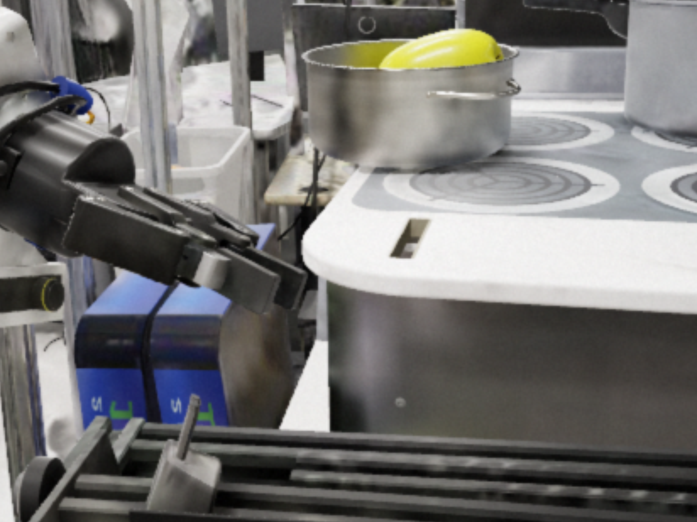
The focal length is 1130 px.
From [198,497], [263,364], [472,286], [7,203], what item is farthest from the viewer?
[263,364]

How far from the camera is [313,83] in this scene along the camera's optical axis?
62.3cm

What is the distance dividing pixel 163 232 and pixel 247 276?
0.159 ft

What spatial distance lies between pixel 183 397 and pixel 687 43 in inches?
38.05

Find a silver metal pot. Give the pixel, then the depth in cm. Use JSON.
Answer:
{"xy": [454, 132], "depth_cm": 60.0}

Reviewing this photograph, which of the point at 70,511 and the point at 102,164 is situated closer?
the point at 70,511

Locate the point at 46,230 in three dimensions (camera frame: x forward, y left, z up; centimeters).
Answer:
(60.1, 16.3, 1.6)

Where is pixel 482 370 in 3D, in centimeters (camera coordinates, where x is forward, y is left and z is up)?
(52.0, -6.0, -5.0)

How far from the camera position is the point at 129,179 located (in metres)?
0.644

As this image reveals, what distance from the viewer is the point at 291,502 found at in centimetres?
31.9

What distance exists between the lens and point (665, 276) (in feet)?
1.458

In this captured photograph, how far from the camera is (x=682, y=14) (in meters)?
0.654

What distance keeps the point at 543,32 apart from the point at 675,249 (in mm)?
615

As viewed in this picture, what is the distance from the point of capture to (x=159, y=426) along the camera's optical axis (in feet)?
1.368

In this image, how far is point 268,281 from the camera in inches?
22.24

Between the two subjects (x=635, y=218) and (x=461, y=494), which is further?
(x=635, y=218)

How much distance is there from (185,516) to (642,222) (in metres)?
0.295

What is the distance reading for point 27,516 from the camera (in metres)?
0.333
